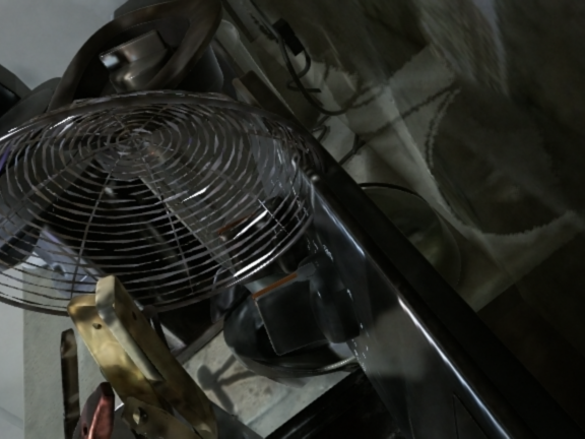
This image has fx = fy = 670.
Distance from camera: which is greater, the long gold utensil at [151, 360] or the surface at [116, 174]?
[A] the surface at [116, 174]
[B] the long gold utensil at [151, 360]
A
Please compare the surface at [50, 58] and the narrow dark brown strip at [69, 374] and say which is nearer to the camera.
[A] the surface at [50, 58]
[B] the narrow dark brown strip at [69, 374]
B
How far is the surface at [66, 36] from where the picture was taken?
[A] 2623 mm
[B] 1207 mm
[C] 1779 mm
B
